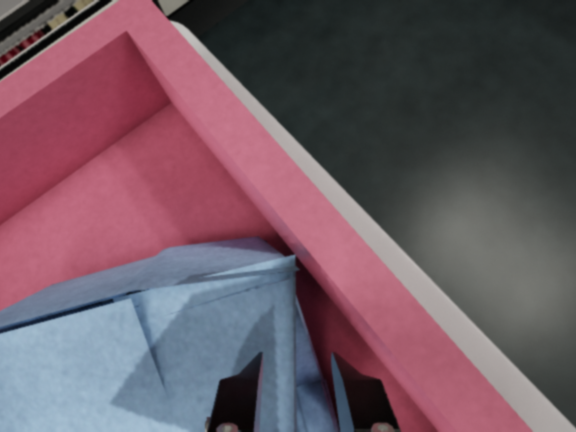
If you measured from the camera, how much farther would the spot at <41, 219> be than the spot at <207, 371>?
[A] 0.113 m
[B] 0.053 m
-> [A]
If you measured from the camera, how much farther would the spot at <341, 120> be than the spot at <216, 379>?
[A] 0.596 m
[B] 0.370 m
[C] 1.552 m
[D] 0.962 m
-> [D]
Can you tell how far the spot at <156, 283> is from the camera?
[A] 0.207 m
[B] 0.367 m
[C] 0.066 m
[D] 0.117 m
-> [A]
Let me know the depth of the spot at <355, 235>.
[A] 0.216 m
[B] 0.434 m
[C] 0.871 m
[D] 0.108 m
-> [A]
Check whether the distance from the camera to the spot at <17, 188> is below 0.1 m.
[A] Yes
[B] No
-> [B]
